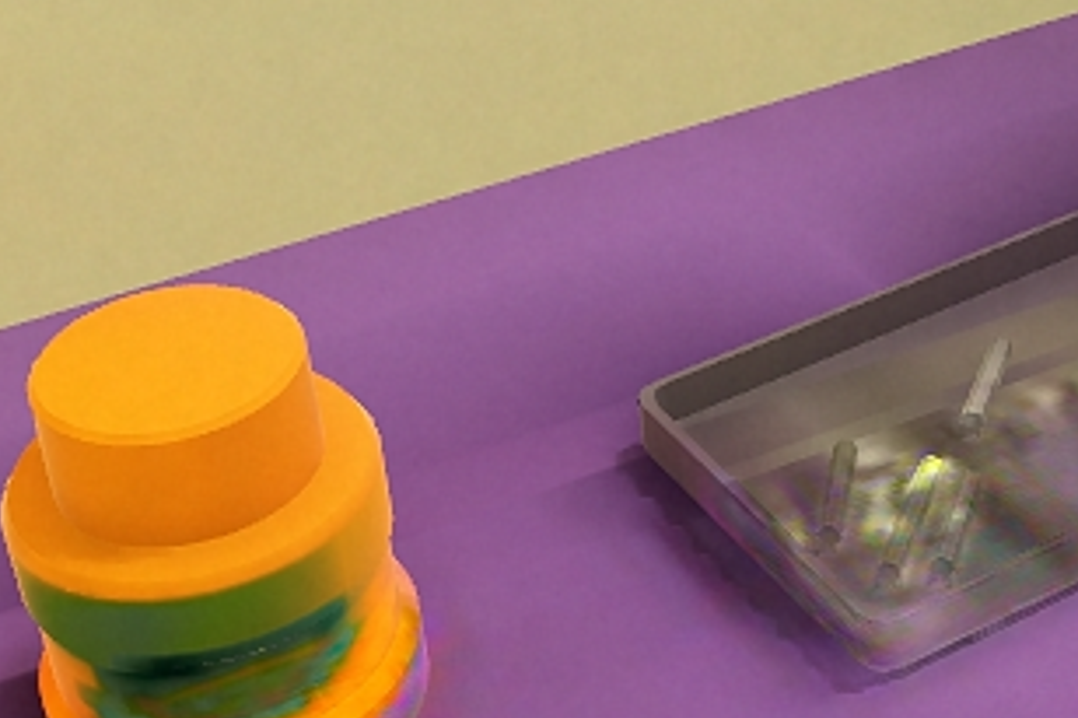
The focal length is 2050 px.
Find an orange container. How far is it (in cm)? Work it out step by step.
Pixel: (166, 639)
Edge pixels: (21, 598), (391, 513)
Size in the image = sqrt((391 - 21)^2 + (598 - 513)^2) = 380 px
Real size ≈ 4.9 cm
Depth = focal length * real size / size in the image = 2050 * 4.9 / 380 = 26.4 cm
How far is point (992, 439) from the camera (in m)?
0.337
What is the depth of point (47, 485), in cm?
27.4
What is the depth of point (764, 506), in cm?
32.6
